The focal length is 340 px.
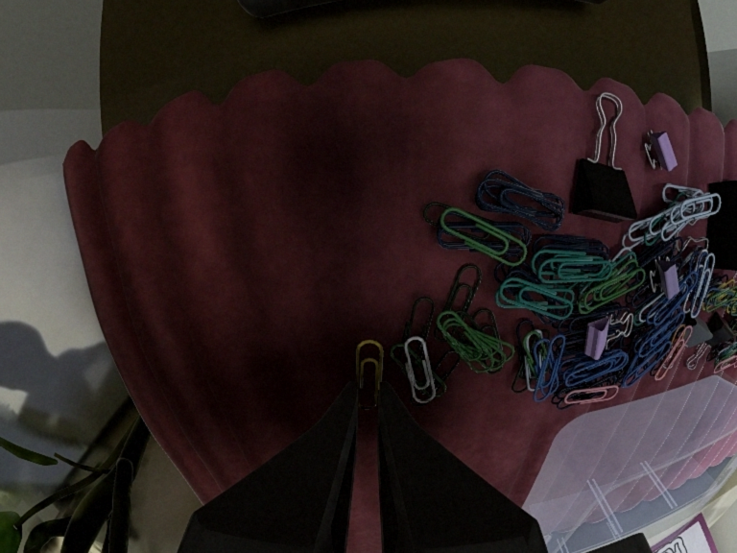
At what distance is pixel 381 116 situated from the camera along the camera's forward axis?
9.2 centimetres

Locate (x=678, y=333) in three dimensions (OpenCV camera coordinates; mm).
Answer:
(145, 27, 111)

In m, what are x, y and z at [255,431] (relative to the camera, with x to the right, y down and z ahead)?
(-0.050, 0.069, 0.136)

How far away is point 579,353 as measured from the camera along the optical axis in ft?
0.356

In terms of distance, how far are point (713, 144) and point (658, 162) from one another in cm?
4.4

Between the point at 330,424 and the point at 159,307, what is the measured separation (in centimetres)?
8.7

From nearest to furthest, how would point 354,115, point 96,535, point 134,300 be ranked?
point 354,115
point 134,300
point 96,535

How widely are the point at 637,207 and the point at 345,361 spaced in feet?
0.411

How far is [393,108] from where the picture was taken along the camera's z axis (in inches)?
3.61

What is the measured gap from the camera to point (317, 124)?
0.094m

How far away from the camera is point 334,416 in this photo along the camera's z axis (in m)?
0.079

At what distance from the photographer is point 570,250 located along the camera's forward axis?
0.310 feet

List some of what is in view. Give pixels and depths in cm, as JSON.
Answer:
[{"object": "potted plant", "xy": [78, 526], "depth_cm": 15.8}, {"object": "green paper clip", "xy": [484, 250], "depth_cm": 9.4}, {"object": "black binder clip", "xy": [612, 193], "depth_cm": 8.7}, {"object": "yellow paper clip", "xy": [377, 370], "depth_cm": 10.4}]

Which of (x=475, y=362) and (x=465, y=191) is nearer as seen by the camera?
(x=465, y=191)

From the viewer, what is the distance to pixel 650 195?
97 millimetres

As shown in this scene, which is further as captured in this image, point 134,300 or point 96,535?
point 96,535

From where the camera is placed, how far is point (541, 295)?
0.108 meters

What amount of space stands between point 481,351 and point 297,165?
0.271 feet
